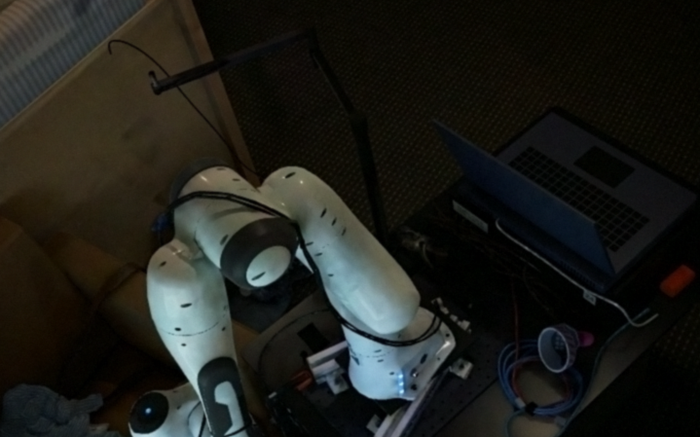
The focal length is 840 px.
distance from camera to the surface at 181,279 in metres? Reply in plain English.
Looks like 1.12 m.
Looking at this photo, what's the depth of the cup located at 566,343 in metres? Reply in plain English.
Around 1.60 m.
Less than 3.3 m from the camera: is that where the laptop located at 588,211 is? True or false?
true
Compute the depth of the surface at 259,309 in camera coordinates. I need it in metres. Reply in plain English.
Its depth is about 2.64 m.
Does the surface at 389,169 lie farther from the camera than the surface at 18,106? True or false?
true
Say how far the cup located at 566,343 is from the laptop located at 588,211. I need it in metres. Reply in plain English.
That's roughly 0.30 m.
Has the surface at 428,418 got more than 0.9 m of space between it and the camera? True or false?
true
